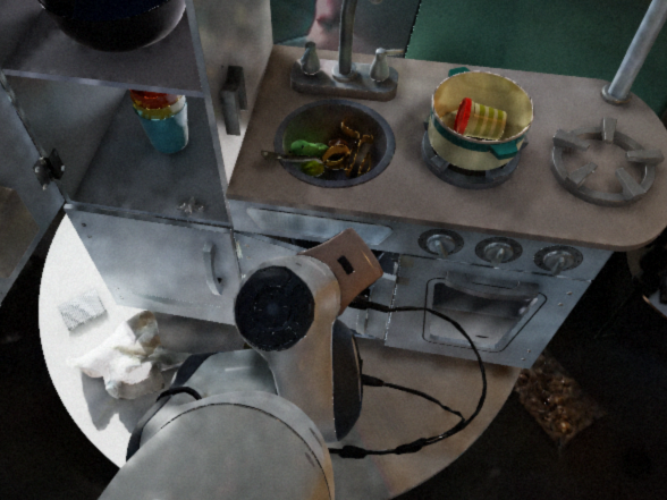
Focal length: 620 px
Query: Give the 3D distance separating the heat sink seen at <74, 307> and point <377, 74>.
Result: 0.741 metres
Query: Has the crumpled cloth seen at <136, 356> got more than 0.86 metres of space between it and the camera?
Result: Yes
Query: is the heat sink seen at <74, 307> further away than 2 metres from cam
Result: No
